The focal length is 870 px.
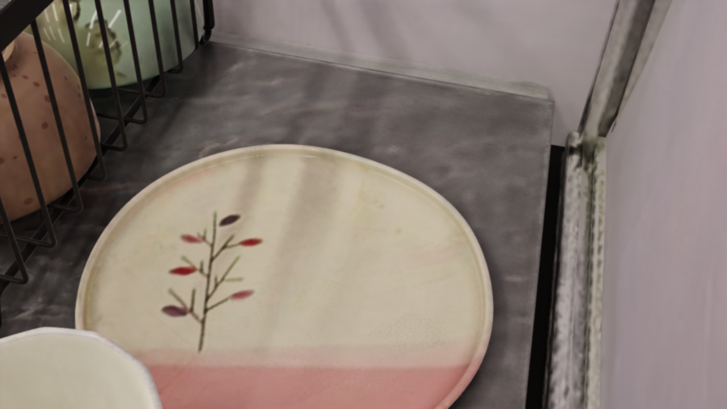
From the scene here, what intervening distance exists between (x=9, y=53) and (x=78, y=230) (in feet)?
0.337

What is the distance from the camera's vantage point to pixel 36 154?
436mm

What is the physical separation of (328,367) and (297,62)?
0.254 m

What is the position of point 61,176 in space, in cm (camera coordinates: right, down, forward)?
(-15.7, -1.5, 45.2)

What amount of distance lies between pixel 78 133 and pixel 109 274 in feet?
0.252

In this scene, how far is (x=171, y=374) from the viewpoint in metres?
0.412

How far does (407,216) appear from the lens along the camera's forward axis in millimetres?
489

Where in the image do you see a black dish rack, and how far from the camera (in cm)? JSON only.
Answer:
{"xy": [17, 13], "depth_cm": 35.5}

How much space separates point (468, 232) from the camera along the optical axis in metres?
0.470

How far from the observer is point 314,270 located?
0.462 m

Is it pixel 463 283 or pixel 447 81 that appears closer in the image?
pixel 463 283

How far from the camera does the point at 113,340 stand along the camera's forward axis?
1.380ft

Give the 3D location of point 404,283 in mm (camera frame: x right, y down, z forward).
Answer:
(22, 42, 458)

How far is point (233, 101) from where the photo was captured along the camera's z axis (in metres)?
0.567

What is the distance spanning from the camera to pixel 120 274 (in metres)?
0.450

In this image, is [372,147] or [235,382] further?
[372,147]

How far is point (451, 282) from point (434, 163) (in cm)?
10.2

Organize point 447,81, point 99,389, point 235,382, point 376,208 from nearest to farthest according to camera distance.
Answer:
point 99,389, point 235,382, point 376,208, point 447,81
